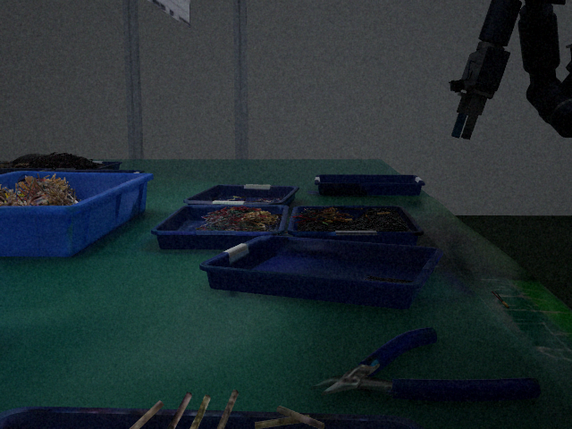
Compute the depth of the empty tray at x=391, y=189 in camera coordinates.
About 130 cm.
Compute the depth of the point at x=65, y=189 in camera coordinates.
About 109 cm.
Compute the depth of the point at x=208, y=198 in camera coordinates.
About 118 cm.
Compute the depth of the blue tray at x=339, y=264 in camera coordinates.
About 73 cm.
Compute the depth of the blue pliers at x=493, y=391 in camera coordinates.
About 40 cm.
